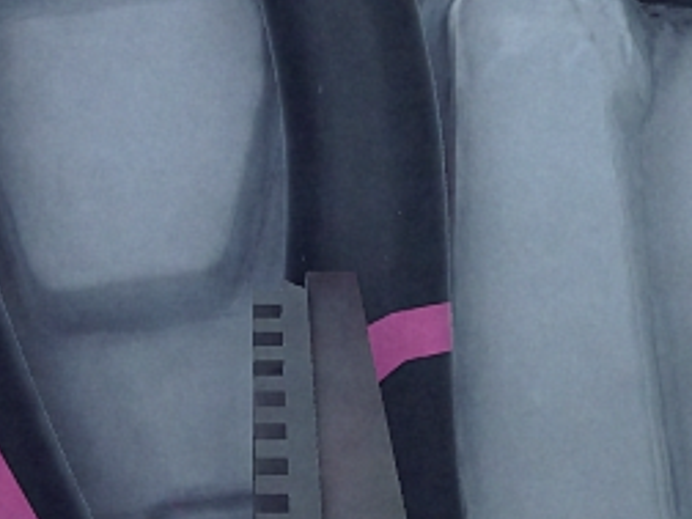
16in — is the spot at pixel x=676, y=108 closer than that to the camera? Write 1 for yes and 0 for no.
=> 1
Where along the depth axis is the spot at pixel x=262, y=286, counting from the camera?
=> 7.4in
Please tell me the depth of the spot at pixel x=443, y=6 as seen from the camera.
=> 7.1in
